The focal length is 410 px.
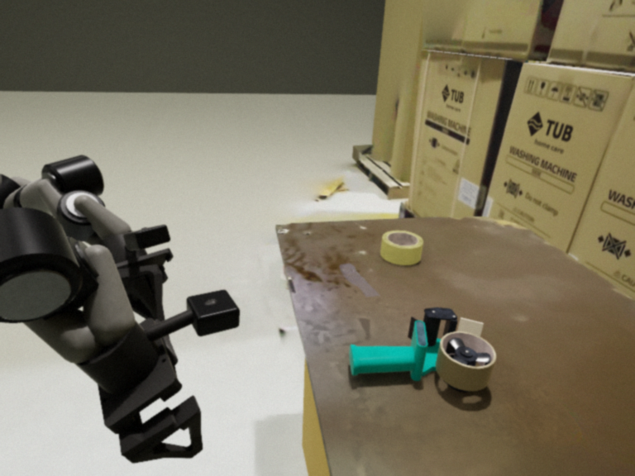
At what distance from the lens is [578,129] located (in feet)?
4.745

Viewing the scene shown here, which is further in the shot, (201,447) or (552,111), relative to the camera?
(552,111)

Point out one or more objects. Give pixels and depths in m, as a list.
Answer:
- clear tape strip (357, 281): 0.939 m
- yellowish tape roll (394, 250): 1.005 m
- teal tape dispenser (391, 360): 0.659 m
- beige hollow cylinder (449, 368): 0.633 m

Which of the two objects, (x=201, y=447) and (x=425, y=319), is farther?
(x=425, y=319)

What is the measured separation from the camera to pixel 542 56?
1.715 metres

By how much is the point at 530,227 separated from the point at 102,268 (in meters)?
1.696

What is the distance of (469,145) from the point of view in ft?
6.982

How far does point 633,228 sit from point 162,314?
1.357 m

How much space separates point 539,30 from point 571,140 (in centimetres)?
51.4

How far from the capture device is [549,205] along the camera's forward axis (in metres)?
1.581

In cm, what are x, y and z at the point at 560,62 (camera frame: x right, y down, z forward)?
(89.3, -64.5, 152.0)

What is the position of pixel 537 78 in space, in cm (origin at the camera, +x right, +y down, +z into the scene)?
(86.2, -62.6, 162.1)

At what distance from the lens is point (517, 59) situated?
1742 millimetres

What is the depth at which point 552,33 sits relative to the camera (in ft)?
5.492

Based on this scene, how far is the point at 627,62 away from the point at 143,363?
61.90 inches

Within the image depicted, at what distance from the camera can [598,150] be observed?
1373 mm

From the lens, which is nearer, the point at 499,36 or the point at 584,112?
the point at 584,112

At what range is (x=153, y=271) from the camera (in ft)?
1.852
